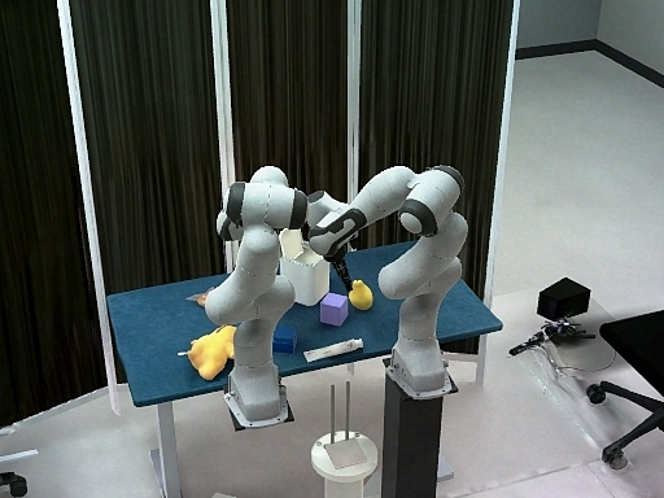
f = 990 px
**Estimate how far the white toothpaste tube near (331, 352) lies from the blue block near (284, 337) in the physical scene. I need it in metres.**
0.15 meters

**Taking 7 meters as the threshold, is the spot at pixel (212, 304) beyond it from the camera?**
no

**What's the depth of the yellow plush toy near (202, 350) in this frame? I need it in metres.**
2.98 meters

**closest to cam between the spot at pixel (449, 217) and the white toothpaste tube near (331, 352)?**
the spot at pixel (449, 217)

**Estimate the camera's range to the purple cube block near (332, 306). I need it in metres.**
3.21 meters

